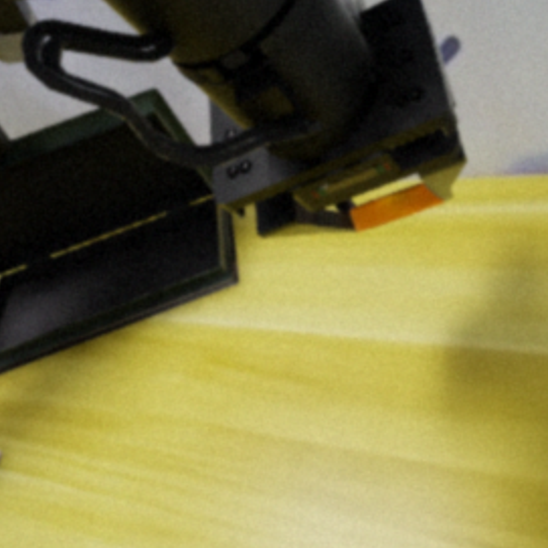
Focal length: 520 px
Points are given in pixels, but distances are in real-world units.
I'd like to know the distance between pixel (132, 247) and pixel (183, 1).
The distance is about 446 millimetres.
Between pixel (148, 43) and pixel (276, 172), what's the distance?
About 70 millimetres apart.
Pick the farther one: pixel (367, 221) or pixel (148, 261).
Looks like pixel (148, 261).
How far from the camera would you say pixel (132, 247) is?
Roughly 571 millimetres from the viewpoint.
